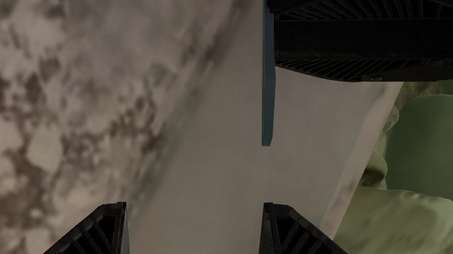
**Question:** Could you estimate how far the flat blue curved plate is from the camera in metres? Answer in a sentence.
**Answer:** The distance from the camera to the flat blue curved plate comes out to 0.170 m.

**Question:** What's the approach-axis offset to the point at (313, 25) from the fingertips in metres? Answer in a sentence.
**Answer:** Along where the gripper points, the separation between its tips and the point at (313, 25) is 0.122 m.

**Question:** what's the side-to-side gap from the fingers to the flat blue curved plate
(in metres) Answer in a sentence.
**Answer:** Compared with the fingertips, the flat blue curved plate sits off to the side by 0.022 m to the right.

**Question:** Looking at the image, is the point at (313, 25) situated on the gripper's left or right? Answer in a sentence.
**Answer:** In the photo, the point at (313, 25) is found to the right of the gripper.

